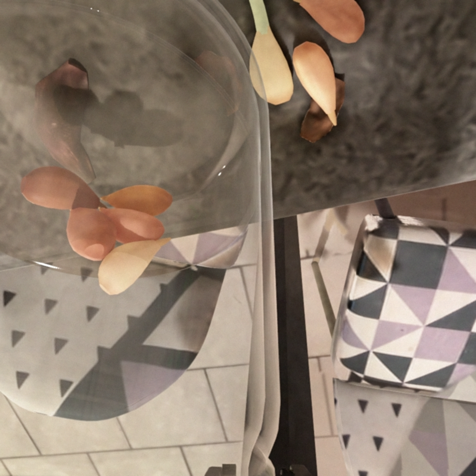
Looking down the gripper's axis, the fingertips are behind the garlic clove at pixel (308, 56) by 0.103 meters.
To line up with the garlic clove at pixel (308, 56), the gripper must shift right.
